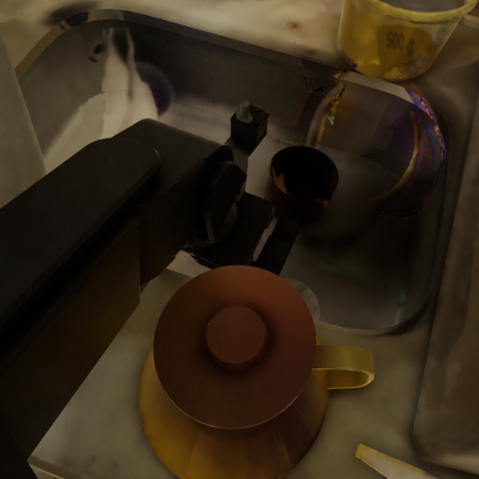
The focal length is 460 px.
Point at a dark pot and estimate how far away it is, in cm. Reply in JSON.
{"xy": [293, 182], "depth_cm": 54.1}
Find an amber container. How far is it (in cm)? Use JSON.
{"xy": [216, 366], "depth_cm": 21.9}
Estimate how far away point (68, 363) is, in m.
0.193
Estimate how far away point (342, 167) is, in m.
0.559
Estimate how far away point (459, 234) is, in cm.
33.9
